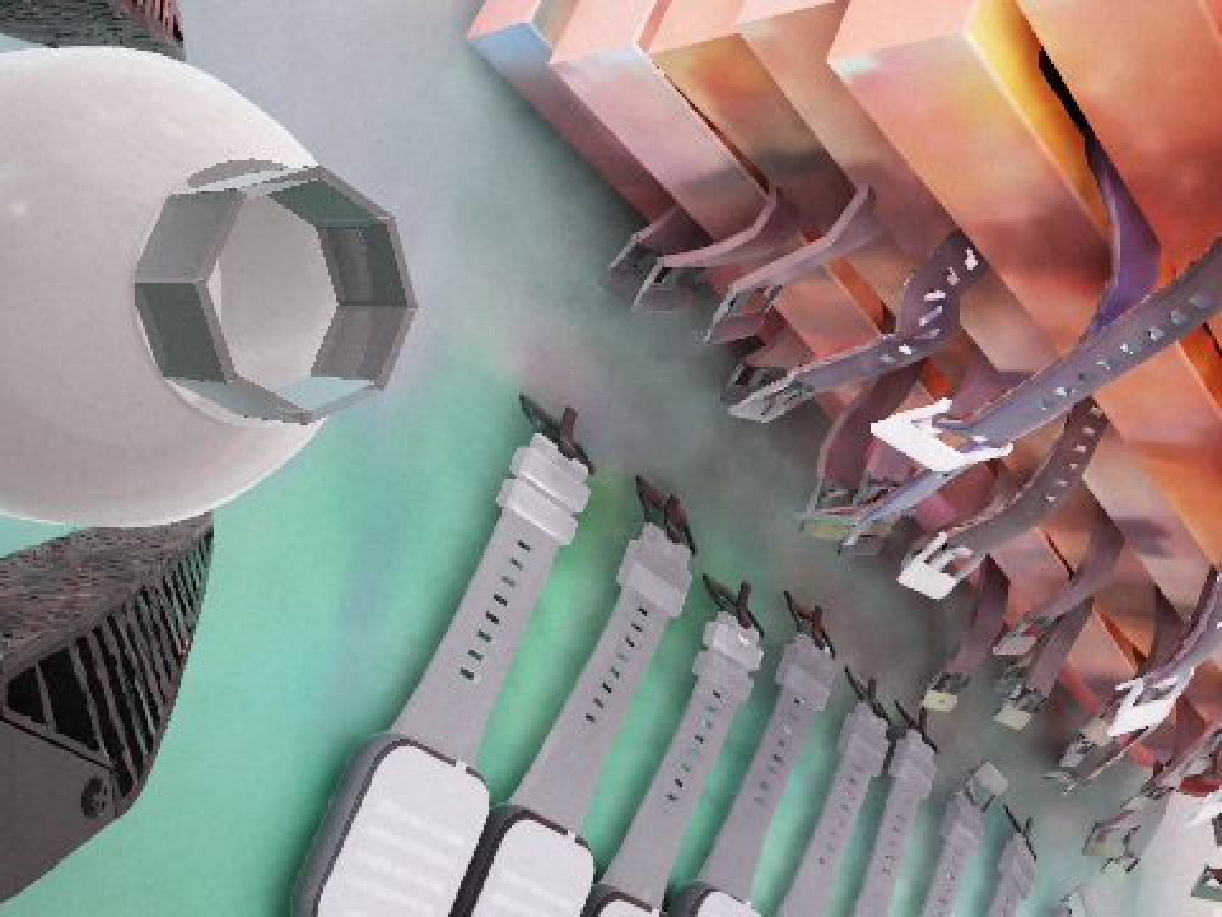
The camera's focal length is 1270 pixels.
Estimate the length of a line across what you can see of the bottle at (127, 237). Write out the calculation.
Physical size ≈ 6.2 cm
Edges: (127, 49), (127, 527)
Size in the image = 527 - 49 = 478 px
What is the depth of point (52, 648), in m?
0.138
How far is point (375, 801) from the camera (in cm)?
26.0
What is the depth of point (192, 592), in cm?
17.8
